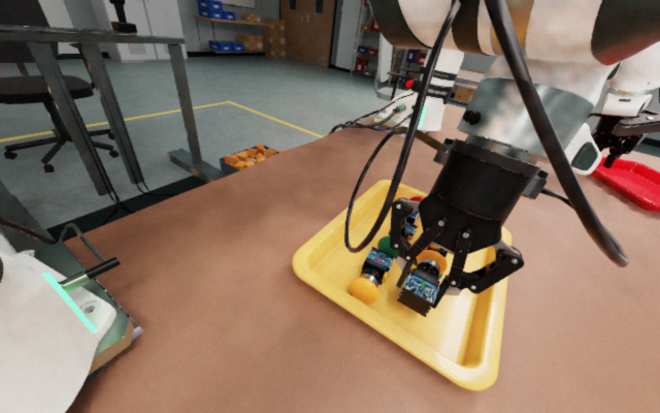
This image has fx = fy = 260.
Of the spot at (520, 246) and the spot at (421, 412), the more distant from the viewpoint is the spot at (520, 246).
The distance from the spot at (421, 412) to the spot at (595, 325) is 0.302 m.
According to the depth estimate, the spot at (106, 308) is 0.251 m from the camera.
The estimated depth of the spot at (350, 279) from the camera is 0.366 m.
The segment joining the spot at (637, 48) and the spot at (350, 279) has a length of 0.327 m.
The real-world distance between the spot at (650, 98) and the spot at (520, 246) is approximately 0.548 m.
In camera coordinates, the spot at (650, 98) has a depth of 0.616 m.
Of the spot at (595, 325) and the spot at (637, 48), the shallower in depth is the spot at (637, 48).
